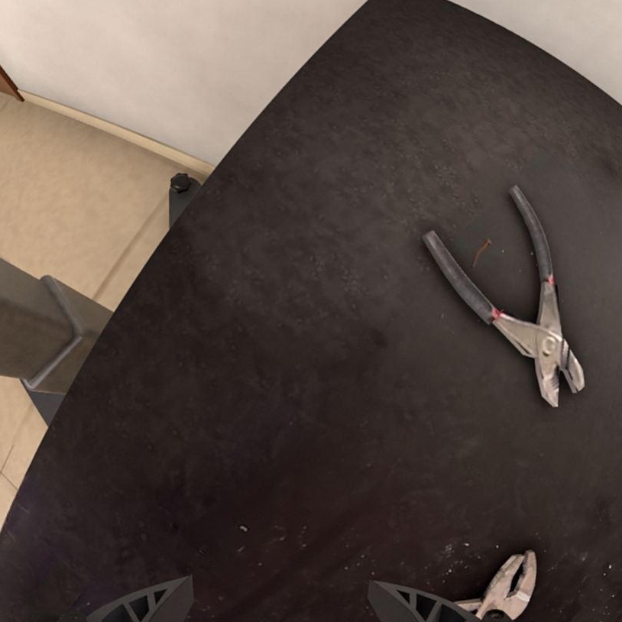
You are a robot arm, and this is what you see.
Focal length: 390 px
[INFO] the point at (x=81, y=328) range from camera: 42.5 cm.
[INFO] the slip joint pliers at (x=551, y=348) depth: 24.5 cm.
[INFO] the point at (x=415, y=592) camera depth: 12.7 cm.
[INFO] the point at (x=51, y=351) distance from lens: 40.1 cm.
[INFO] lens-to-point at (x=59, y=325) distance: 38.9 cm.
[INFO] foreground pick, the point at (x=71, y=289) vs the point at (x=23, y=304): The point at (x=23, y=304).
